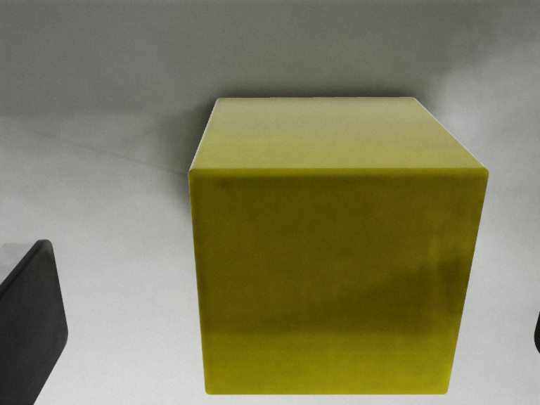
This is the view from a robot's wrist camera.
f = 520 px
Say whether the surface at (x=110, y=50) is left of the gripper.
yes
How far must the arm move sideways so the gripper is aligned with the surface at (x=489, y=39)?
1.8 inches right
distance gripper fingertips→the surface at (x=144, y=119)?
approximately 2.2 inches
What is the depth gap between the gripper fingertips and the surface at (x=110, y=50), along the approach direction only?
approximately 1.5 inches
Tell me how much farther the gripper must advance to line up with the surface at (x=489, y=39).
approximately 1.5 inches
